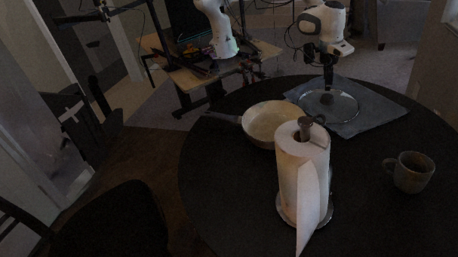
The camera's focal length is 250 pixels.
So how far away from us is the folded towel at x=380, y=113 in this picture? 103.4 cm
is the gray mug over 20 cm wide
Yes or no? no
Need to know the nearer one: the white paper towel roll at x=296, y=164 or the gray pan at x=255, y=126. the white paper towel roll
